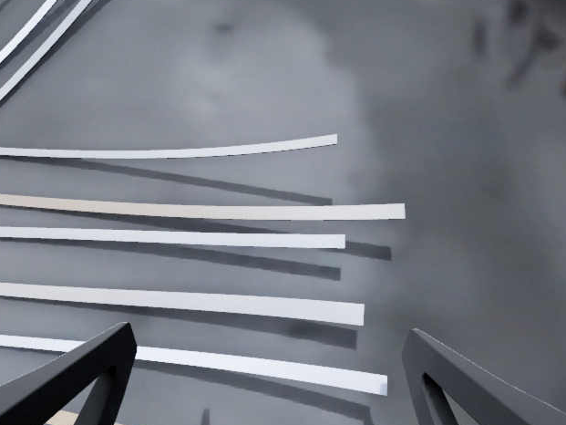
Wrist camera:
Guess how far the point at column 147, row 352 is from the lens. Use centimeters. Just the number. 17.2
Length of the straight line joining the point at column 314, row 378 and the point at column 36, row 376? Use centimeters. Just the number. 12.7
Estimate depth: the point at column 36, row 376. Use centimeters. Just the number. 6.2
Which one is closer to the lens, the point at column 92, row 421 or the point at column 75, row 297, in this image? point at column 92, row 421
How far into the scene is the point at column 140, row 212, counting from the camera? Use centimeters. Just the number. 21.9
